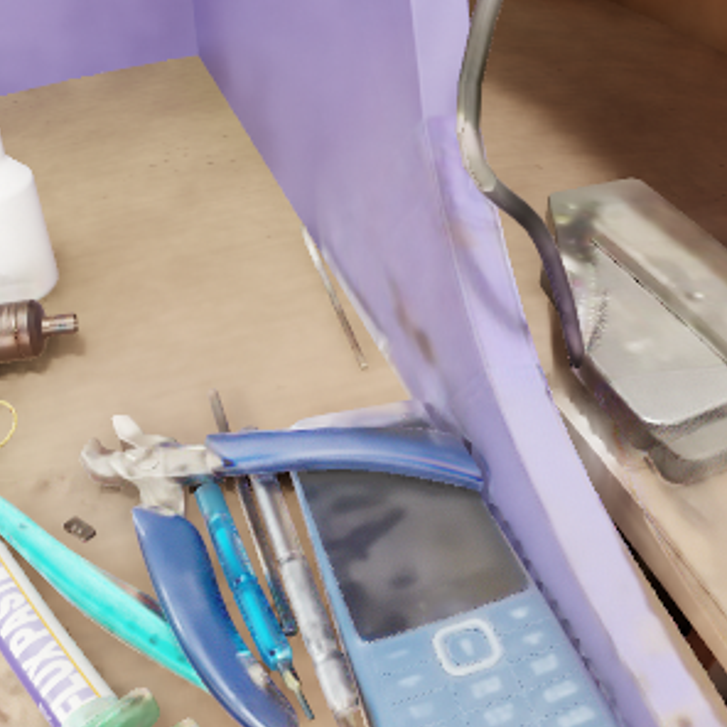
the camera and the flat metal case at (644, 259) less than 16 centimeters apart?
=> no
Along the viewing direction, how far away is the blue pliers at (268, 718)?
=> about 16.6 centimeters
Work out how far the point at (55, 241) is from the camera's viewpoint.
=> about 35.3 centimeters
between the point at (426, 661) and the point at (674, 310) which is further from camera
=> the point at (674, 310)
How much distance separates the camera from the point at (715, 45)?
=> about 65.5 centimeters
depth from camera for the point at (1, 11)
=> about 47.2 centimeters
